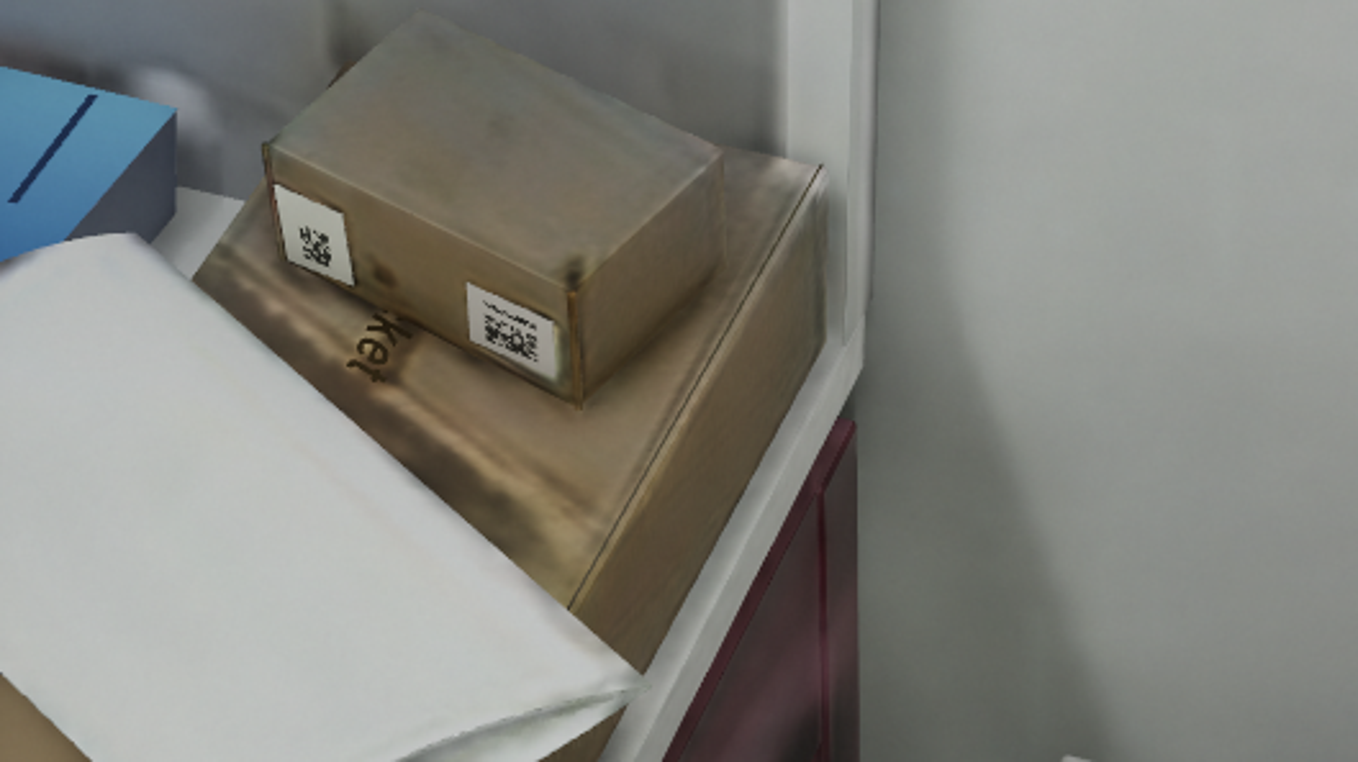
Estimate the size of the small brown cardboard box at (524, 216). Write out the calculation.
Physical span ≈ 14.2 cm
Edges: (308, 107), (690, 300)
Apparent span = √((690 − 308)² + (300 − 107)²) = 428 px
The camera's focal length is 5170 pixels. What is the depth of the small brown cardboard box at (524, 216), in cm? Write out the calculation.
Distance from the camera = focal length × physical span ÷ apparent span = 5170 × 14.2 ÷ 428 = 171.5 cm
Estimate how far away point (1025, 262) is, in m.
1.836
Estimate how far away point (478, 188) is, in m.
1.681
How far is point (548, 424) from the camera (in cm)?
166.9
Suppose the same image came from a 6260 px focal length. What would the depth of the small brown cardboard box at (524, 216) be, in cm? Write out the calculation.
Distance from the camera = focal length × physical span ÷ apparent span = 6260 × 14.2 ÷ 428 = 207.7 cm
